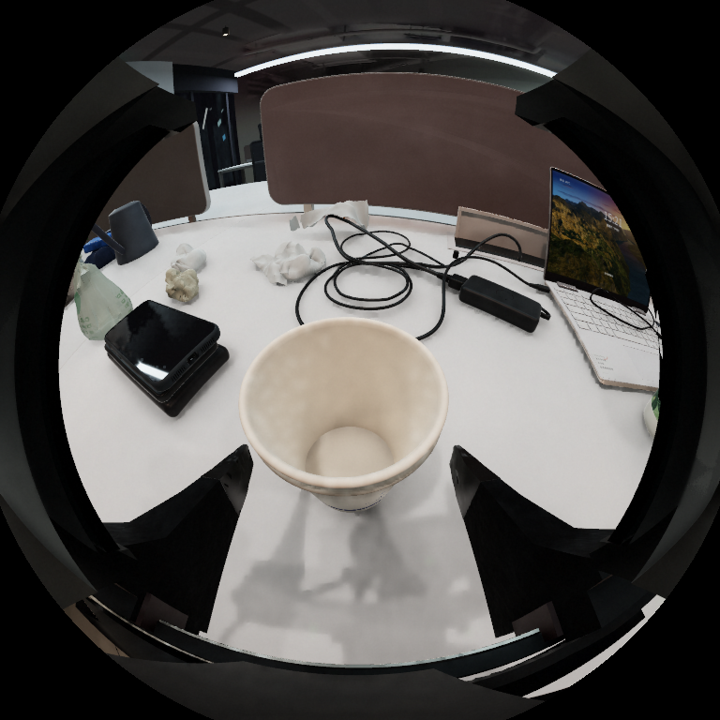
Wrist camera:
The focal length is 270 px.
distance from the black phone at pixel [155, 353] to the crumpled brown paper at pixel [182, 292] is roughly 0.16 m
The camera sees the black power adapter cord at pixel [404, 290] at a depth of 0.29 m.
The spot at pixel [404, 326] appears at a camera distance of 0.27 m.
From where the picture was taken, the crumpled brown paper at pixel [182, 292] is about 0.30 m away.
Of the black phone at pixel [155, 353] and the dark grey container at pixel [139, 236], the one farther from the camera is the dark grey container.
As far as I can tell, the paper cup at pixel [376, 385] is 0.14 m from the camera.
